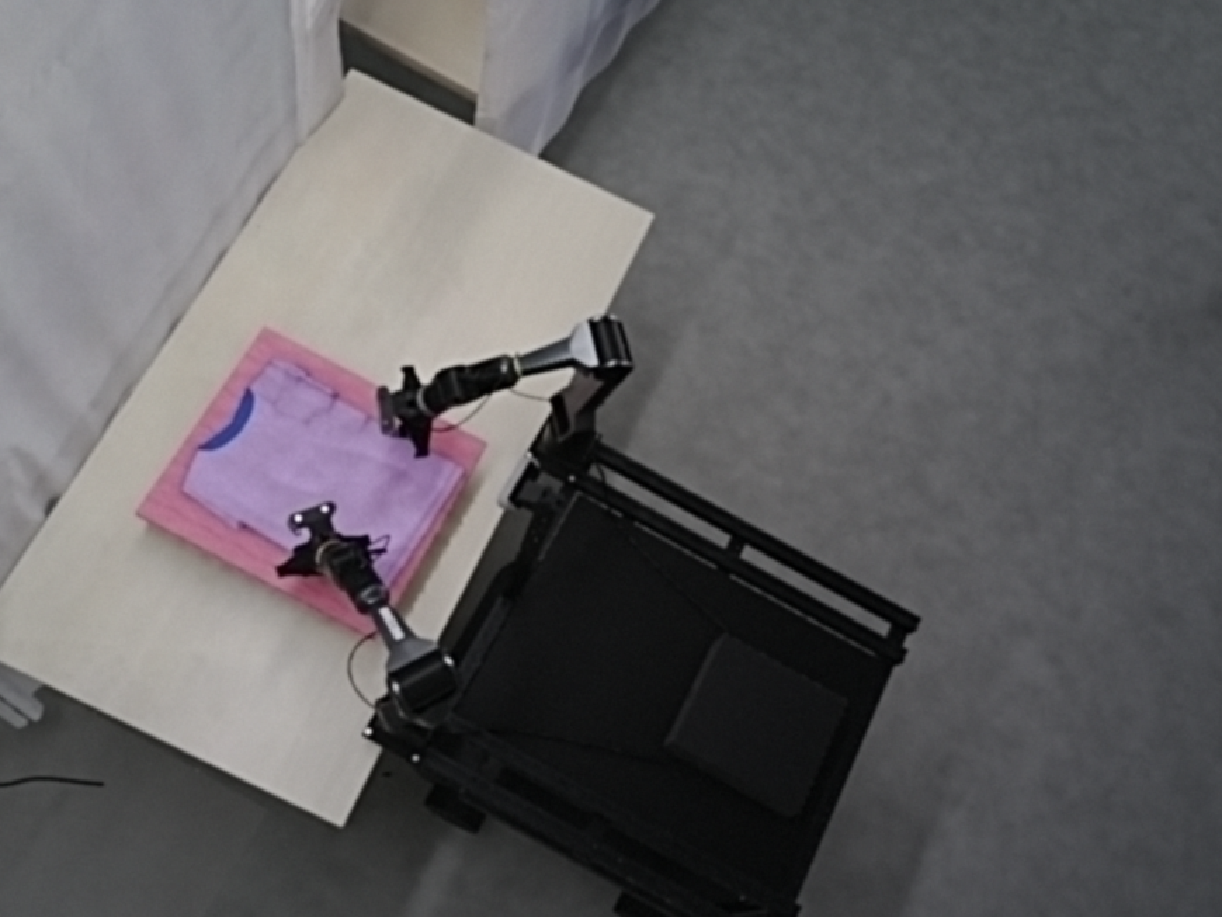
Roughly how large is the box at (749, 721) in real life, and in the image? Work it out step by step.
Physical size ≈ 26.7 cm
Edges: (690, 689), (821, 761)
Size in the image = √((821 − 690)² + (761 − 689)²) = 149 px
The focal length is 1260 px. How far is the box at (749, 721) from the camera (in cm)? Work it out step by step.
Distance = focal length × physical size ÷ size in the image = 1260 × 26.7 ÷ 149 = 225.8 cm
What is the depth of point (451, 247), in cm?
259.1
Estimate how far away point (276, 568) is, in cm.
205.4
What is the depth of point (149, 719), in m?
2.170
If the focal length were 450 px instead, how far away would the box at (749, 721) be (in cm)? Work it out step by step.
Distance = focal length × physical size ÷ size in the image = 450 × 26.7 ÷ 149 = 80.6 cm
